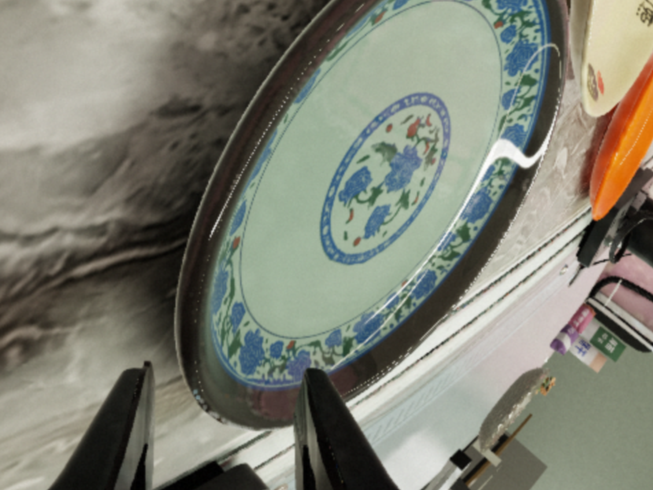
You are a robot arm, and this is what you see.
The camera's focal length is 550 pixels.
**Quick one: depth of the surface at (168, 164)? Measure in mm.**
97 millimetres from the camera.

**Compute the depth of the surface at (388, 99) in camera coordinates. Measure in mm.**
It's roughly 127 millimetres from the lens.

**The orange plate seen at (626, 151) to the patterned plate seen at (402, 184), how far? Measure in mm.**
I'd say 345 millimetres.

